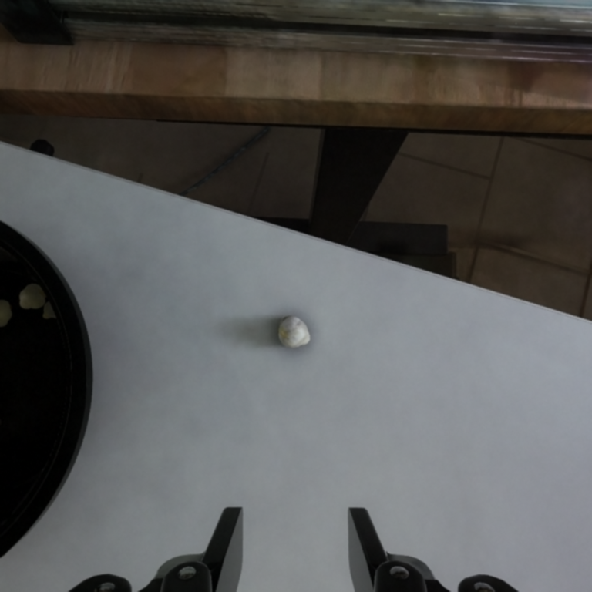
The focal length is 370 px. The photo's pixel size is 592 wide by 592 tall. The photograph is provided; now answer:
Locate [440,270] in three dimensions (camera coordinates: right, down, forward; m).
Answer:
(0.392, -0.070, 0.993)

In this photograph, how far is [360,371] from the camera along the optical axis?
22.1 cm

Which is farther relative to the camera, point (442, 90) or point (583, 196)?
point (583, 196)

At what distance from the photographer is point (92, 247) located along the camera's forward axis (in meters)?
0.228

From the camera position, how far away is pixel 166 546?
208mm

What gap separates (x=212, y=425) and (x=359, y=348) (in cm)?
9.9

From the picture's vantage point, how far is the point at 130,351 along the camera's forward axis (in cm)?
22.1

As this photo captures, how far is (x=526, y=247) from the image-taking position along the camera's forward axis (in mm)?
1003

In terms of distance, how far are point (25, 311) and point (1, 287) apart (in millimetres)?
21

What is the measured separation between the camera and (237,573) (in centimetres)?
12.3

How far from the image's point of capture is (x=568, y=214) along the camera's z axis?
101.5 centimetres

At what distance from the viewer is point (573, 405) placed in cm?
21.9

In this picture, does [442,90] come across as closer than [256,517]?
No

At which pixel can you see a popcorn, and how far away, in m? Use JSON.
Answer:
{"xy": [35, 294], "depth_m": 0.210}

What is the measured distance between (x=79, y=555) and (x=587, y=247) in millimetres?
1251

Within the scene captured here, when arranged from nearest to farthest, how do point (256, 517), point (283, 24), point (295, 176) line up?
point (256, 517) < point (283, 24) < point (295, 176)

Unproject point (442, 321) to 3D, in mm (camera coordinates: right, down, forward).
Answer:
(90, 15, 225)

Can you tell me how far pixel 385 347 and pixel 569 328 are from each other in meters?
0.114
